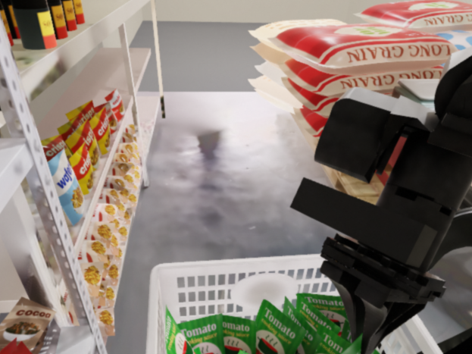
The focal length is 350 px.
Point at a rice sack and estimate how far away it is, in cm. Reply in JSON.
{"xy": [351, 44], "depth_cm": 176.5}
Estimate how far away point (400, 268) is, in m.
0.259
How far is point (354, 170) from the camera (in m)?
0.300
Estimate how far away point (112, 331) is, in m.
1.205
